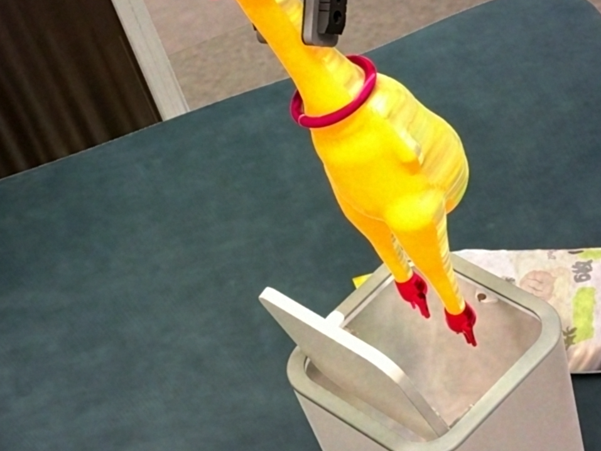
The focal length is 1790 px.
1. The yellow rubber chicken at pixel (362,133) and point (555,365): which one is nearer to the camera?
I'd say the yellow rubber chicken at pixel (362,133).
2. If I drew a straight line from the yellow rubber chicken at pixel (362,133) to point (323,414), how long would it be? (in centimetres) Roughly is fine.
The distance is about 23 centimeters.
3. Point (462,313) is how far from the camera? (in centimetres) Roughly is fine.
It's about 102 centimeters away.
